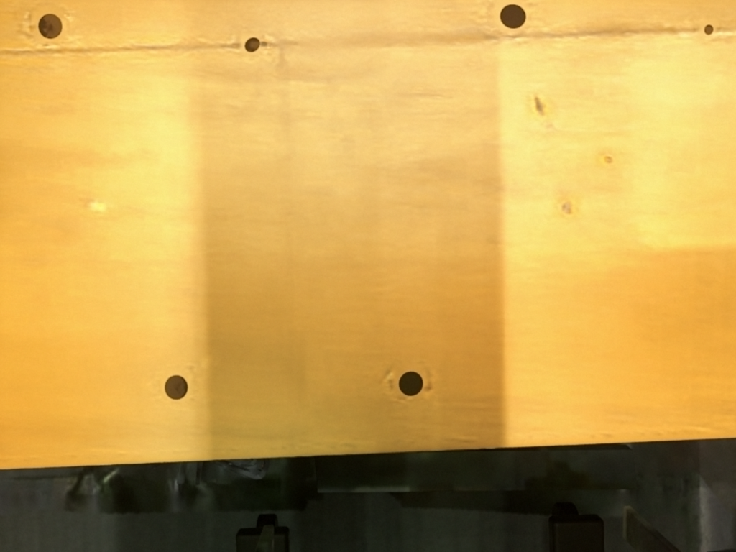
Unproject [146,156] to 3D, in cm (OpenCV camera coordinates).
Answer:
(-7.6, -4.1, 27.0)

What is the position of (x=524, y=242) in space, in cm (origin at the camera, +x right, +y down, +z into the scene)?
(5.4, -1.2, 27.2)

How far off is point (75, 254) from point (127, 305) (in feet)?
0.081

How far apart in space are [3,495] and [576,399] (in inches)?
42.12

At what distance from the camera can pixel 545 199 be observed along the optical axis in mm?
272

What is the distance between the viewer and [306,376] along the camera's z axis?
0.270 m

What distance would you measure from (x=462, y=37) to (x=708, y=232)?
10.9cm

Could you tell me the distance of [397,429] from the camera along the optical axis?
0.271 m

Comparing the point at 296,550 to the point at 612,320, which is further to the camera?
the point at 296,550

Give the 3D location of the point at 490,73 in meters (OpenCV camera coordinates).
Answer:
(0.043, -0.070, 0.272)

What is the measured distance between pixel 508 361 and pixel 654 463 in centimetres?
97.3

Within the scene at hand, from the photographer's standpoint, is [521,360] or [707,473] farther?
[707,473]

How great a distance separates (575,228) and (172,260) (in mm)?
140

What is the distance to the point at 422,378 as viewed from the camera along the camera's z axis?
0.271 meters

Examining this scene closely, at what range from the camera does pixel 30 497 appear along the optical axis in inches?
44.12

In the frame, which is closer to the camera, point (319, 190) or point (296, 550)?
point (319, 190)

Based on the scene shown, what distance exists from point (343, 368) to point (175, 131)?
10.0 cm

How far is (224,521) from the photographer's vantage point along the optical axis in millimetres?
1126

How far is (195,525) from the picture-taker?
3.691 ft

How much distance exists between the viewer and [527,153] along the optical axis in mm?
272

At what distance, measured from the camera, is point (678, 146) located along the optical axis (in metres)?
0.273
